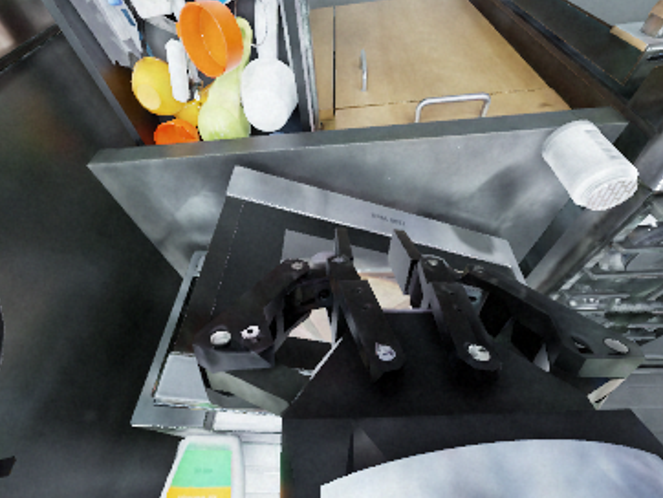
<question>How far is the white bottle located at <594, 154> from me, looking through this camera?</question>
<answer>30.2 cm</answer>
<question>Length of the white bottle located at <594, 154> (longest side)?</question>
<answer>10.8 cm</answer>
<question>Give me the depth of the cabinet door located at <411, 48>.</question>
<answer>60.4 cm</answer>
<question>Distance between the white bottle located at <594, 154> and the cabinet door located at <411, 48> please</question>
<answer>46.7 cm</answer>
